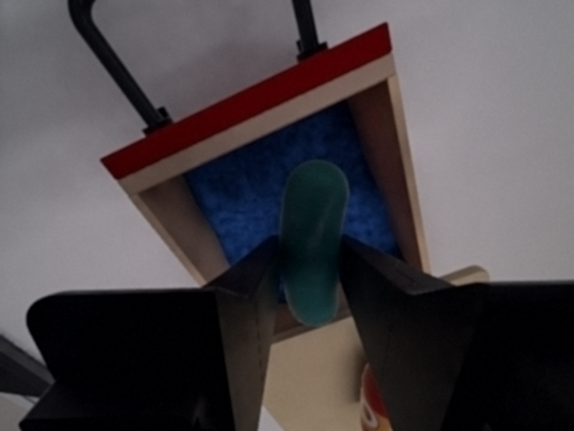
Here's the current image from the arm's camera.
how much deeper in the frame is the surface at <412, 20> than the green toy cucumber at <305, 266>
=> 72 mm.
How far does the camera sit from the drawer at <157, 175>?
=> 93 mm.
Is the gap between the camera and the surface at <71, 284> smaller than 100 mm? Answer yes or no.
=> No.
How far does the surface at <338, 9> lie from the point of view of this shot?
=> 154 mm.
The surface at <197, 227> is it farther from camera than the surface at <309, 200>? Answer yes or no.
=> Yes.
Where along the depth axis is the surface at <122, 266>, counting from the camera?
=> 218 mm.
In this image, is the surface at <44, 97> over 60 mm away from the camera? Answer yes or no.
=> Yes.
